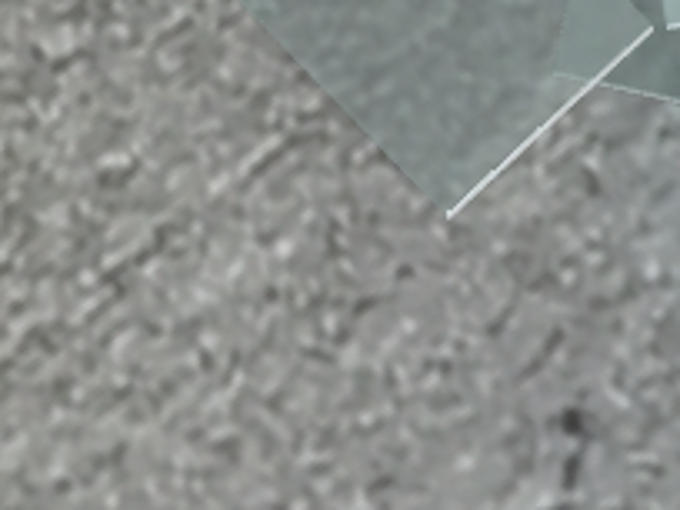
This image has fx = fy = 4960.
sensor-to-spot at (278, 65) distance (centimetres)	100.2
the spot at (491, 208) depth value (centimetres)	99.6
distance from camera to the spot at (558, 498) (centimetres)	98.5
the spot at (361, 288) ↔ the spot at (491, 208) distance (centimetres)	3.1
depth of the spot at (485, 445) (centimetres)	98.7
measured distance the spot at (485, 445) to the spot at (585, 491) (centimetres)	2.2
